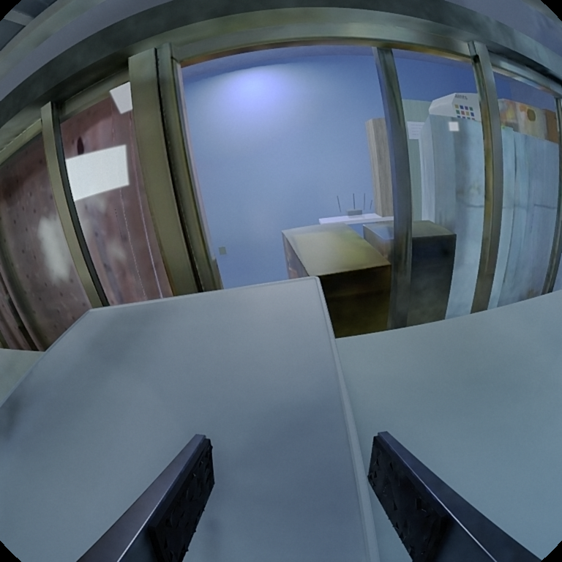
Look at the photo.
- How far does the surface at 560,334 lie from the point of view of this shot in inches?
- 6.4 in.
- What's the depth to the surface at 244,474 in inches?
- 3.6 in.
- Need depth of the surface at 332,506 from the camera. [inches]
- 2.9 in.
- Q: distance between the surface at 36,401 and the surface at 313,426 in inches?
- 8.7 in.
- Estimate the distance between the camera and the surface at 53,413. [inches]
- 4.9 in.
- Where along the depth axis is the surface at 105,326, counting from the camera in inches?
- 9.4 in.
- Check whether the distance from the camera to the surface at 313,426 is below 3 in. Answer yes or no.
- No.
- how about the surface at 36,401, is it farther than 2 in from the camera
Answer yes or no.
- Yes.
